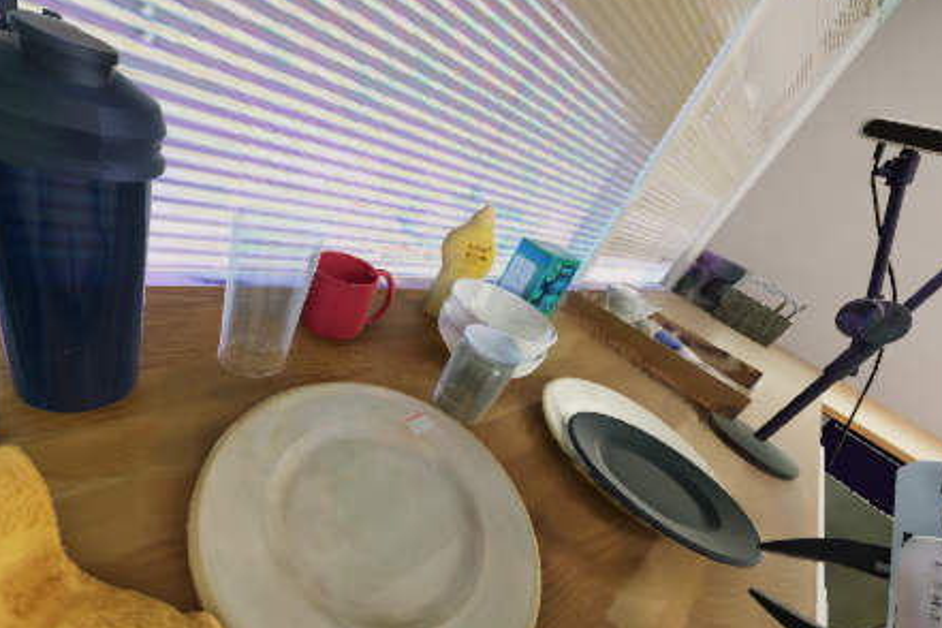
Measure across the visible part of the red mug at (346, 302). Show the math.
Physical size ≈ 10.9 cm
Edges: (335, 339), (361, 258)
Apparent size = √((361 − 335)² + (339 − 258)²) = 85 px
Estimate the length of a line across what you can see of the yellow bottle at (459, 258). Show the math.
Physical size ≈ 7.9 cm
Edges: (440, 251), (488, 270)
Apparent size = √((488 − 440)² + (270 − 251)²) = 52 px
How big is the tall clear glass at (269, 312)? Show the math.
Physical size ≈ 15.5 cm
Edges: (263, 375), (280, 209)
Apparent size = √((280 − 263)² + (375 − 209)²) = 167 px
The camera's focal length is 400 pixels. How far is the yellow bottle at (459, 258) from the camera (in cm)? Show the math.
Depth = focal length × physical size / apparent size = 400 × 7.9 / 52 = 60.8 cm
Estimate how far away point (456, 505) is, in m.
0.342
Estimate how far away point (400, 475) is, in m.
0.345
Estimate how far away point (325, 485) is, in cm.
30.8
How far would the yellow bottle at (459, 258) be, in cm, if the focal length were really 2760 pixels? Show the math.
Depth = focal length × physical size / apparent size = 2760 × 7.9 / 52 = 419.3 cm
